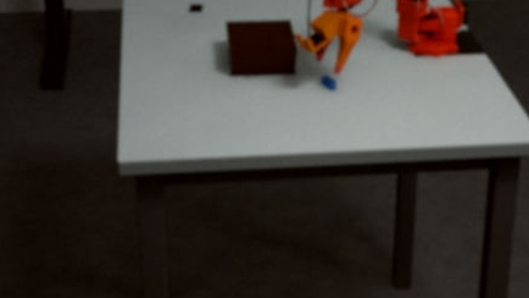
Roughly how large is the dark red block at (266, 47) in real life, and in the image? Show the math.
Actual size ≈ 12.0 cm
Edges: (226, 49), (297, 46)
Apparent size = √((297 − 226)² + (49 − 46)²) = 71 px
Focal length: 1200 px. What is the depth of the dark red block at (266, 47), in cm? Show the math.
Distance from the camera = focal length × actual size / apparent size = 1200 × 12.0 / 71 = 202.8 cm
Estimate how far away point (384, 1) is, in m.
2.423
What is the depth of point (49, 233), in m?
3.004
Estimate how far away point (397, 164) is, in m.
1.885
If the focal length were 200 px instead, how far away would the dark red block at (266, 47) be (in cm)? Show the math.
Distance from the camera = focal length × actual size / apparent size = 200 × 12.0 / 71 = 33.8 cm
